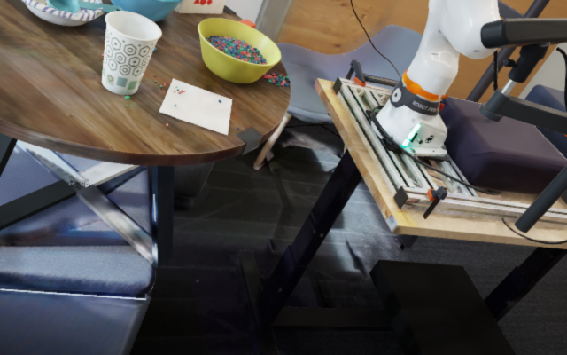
### So how long's the paper cup?
13 centimetres

### The paper cup width?
7 centimetres

### Does the yellow bowl at (244, 72) fit in 30 centimetres of space side to side?
Yes

